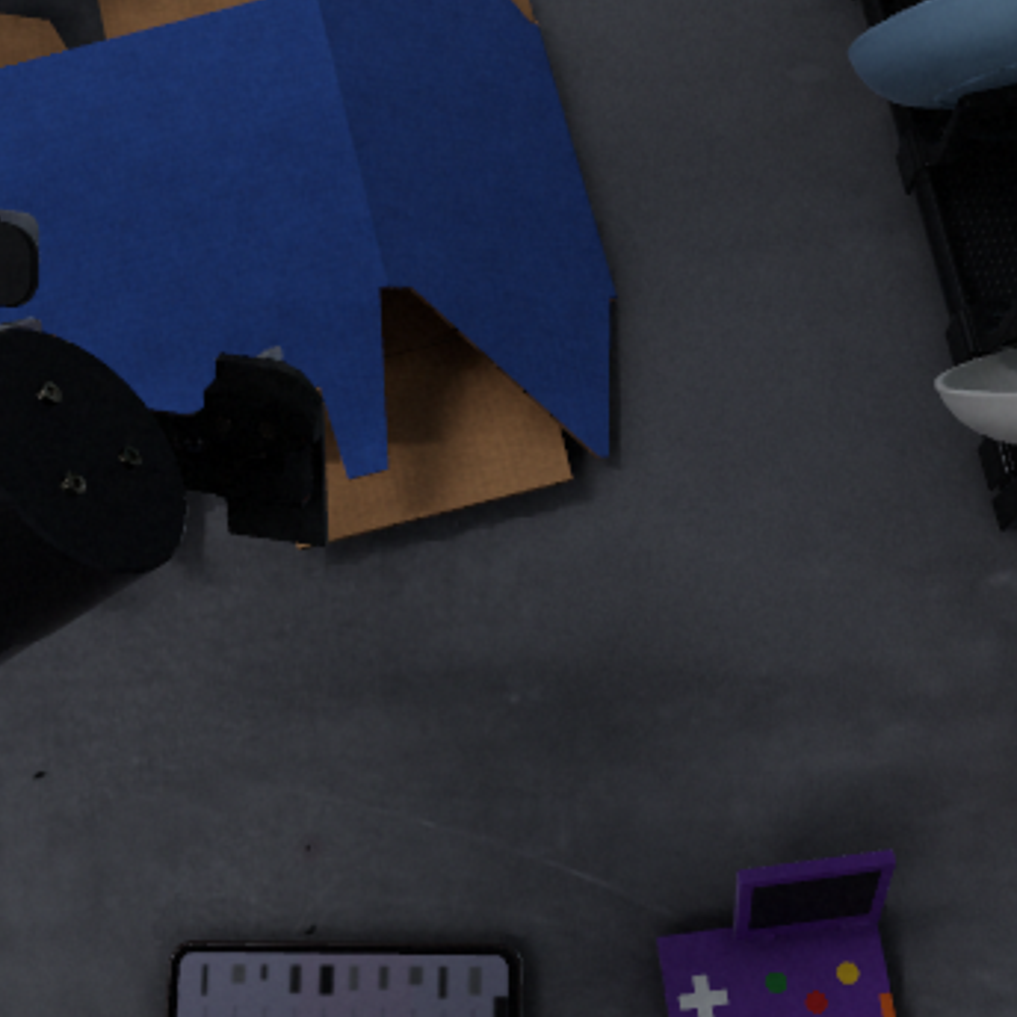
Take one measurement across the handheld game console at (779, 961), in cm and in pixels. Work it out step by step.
Actual span ~ 9.1 cm
Endpoints: (662, 977), (880, 948)
Span in the image = sqrt((880 - 662)**2 + (977 - 948)**2) = 220 px
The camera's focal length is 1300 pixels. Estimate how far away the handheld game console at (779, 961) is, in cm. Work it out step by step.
Distance from the camera = focal length * actual span / span in the image = 1300 * 9.1 / 220 = 53.8 cm
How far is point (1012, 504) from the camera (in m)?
0.570
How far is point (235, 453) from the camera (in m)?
0.406
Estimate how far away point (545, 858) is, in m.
0.575
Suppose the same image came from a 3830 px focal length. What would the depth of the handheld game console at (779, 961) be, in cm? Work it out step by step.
Distance from the camera = focal length * actual span / span in the image = 3830 * 9.1 / 220 = 158.4 cm
